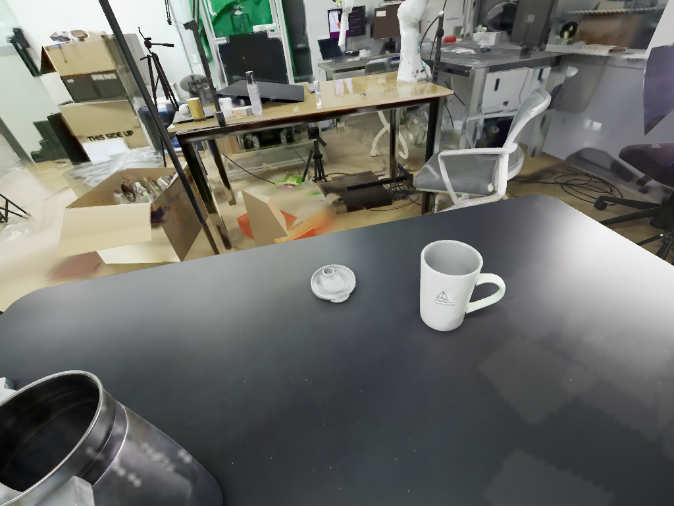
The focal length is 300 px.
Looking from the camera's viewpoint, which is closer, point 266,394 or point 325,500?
point 325,500

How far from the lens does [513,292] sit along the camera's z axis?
54.1 centimetres

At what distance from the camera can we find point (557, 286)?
21.33 inches

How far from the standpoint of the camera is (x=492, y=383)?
41.6 cm

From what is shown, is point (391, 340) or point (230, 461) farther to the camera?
point (391, 340)

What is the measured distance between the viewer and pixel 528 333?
0.472 metres

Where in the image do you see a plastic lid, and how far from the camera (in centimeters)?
[328, 278], 59.9 centimeters

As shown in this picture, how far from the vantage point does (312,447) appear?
37.5 cm

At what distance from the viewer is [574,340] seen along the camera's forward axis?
0.455 metres

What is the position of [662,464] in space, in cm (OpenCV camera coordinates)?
(35.3, 22.9, 32.8)

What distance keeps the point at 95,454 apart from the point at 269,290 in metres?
0.417

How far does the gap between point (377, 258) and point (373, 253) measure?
0.018 m

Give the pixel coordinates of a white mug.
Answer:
(457,259)

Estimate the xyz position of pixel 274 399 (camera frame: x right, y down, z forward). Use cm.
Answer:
(-8.8, 20.7, 42.8)

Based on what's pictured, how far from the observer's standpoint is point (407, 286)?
0.578 m

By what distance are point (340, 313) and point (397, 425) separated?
0.664 feet

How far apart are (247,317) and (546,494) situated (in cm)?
47.1

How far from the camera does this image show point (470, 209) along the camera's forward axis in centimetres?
77.2
